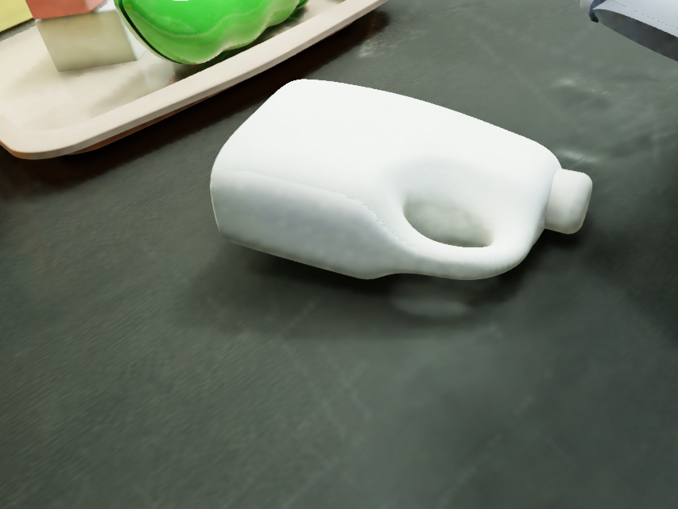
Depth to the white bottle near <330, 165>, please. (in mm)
134 mm
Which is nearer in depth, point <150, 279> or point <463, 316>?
Point <463, 316>
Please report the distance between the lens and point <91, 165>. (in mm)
219 mm
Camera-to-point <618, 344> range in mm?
122 mm
